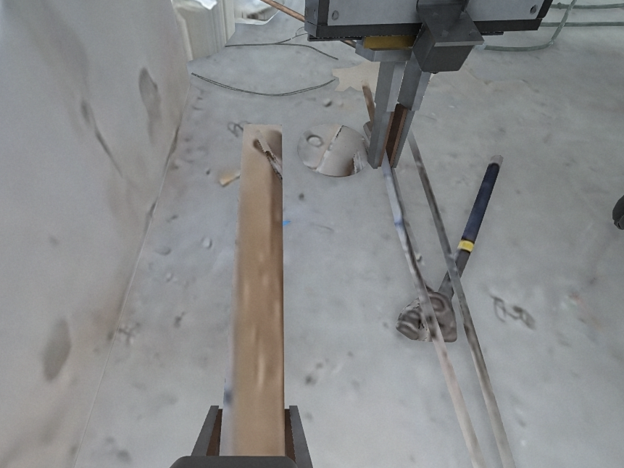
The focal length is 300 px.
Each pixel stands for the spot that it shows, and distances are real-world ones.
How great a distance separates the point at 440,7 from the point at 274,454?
9.78 inches

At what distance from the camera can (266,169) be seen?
0.623 ft

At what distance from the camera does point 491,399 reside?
22.0 cm

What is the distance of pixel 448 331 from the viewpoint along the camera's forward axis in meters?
0.232

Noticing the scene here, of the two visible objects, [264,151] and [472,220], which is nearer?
[264,151]

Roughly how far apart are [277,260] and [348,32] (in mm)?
145

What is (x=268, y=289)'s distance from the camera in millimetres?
148

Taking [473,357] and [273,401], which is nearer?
[273,401]

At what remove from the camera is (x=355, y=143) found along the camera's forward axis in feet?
1.167

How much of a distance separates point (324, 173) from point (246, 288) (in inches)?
8.07

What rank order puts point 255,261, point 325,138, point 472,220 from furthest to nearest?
point 325,138 → point 472,220 → point 255,261

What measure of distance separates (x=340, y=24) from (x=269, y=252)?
0.468 feet

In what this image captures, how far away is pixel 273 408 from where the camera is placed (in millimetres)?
121

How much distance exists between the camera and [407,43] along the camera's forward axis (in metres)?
0.216

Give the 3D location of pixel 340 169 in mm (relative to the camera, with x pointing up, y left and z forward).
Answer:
(66, -25, 332)

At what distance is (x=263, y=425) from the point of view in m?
0.116

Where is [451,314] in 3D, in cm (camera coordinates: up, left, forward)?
(-6.1, -9.9, 23.8)
